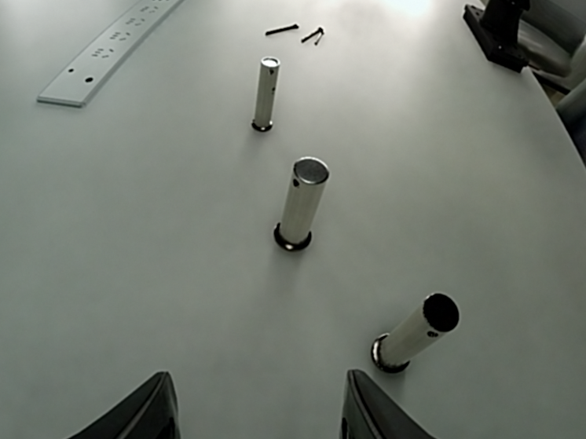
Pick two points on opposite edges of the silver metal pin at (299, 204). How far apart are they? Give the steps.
True size ~ 1.9 cm
Endpoints: (286, 200), (317, 209)
Apparent size = sqrt((317 - 286)**2 + (209 - 200)**2) = 32 px
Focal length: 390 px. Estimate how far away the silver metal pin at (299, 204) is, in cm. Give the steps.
Depth = focal length * true size / apparent size = 390 * 1.9 / 32 = 23.2 cm
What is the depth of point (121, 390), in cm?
18.5
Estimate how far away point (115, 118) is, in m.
0.314
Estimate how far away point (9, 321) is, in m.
0.196
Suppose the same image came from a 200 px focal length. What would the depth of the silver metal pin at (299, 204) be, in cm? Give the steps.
Depth = focal length * true size / apparent size = 200 * 1.9 / 32 = 11.9 cm
